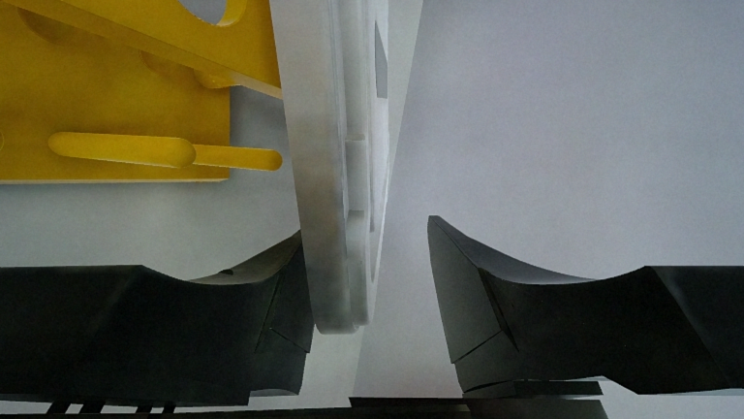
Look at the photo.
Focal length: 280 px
- Which is closer to the gripper's fingertips, point (259,171) or point (66,92)?
(A) point (259,171)
(B) point (66,92)
- (A)
- Tell me the sideways distance I'd have to cover to line up with point (263,215).
(A) right 0.083 m
(B) left 0.083 m
- (B)
